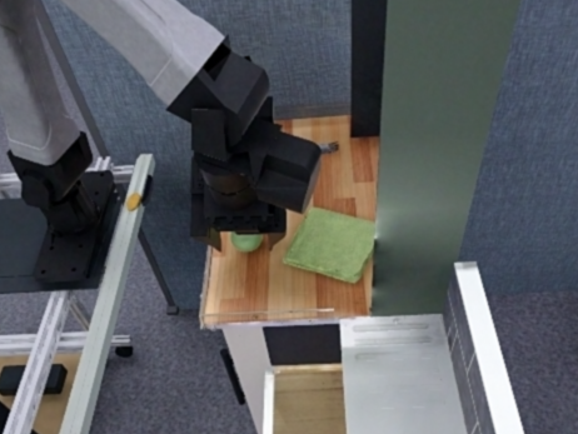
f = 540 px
Distance from the green cloth located at (324, 235) to the spot at pixel (195, 425), in cm? -> 68.3cm
Which one is farther, camera-wise: the green cloth located at (324, 235) or the spot at pixel (524, 395)? -> the spot at pixel (524, 395)
farther from camera: the spot at pixel (195, 425) or the spot at pixel (203, 168)? -> the spot at pixel (195, 425)
What's the distance from my viewpoint to the spot at pixel (1, 128), in cm? -> 204.3cm
is the spot at pixel (214, 274) further away than 39cm from cam -> yes
What is the distance between the camera and the spot at pixel (205, 370), in cm? -> 126.9cm
Less than 31cm between the lens and the spot at pixel (30, 375)? -> no
